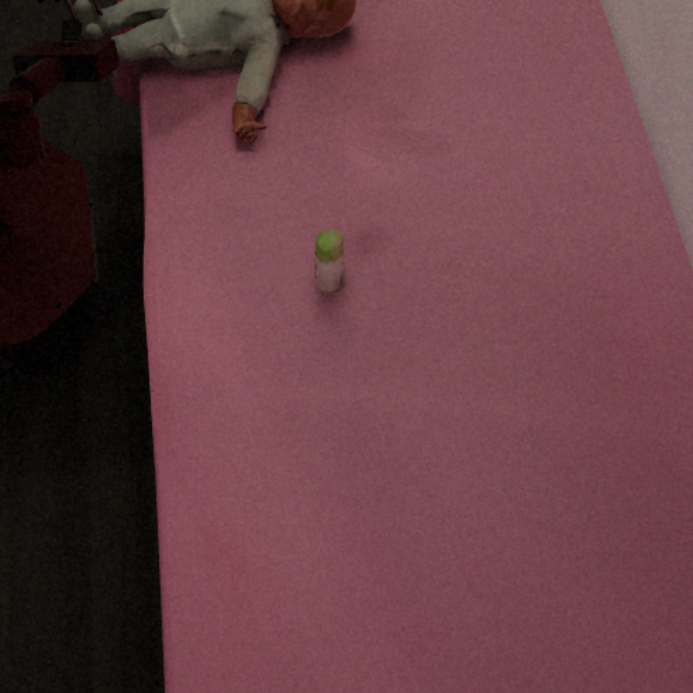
<question>Is the camera more than 5 m away from the baby doll at <223, 11>? Write 1 for yes and 0 for no.</question>
<answer>0</answer>
<question>What distance separates the spot at pixel <399, 192> from the camera (meters)?</question>
<answer>It's about 2.05 m away.</answer>
<question>Please tell me the depth of the small translucent bottle at <330, 282> as seen from the camera. (in meters)</question>
<answer>The depth is 1.90 m.</answer>
<question>Determine the distance from the baby doll at <223, 11> to the small translucent bottle at <330, 282>. (in meters)</question>
<answer>My estimate is 0.56 m.</answer>
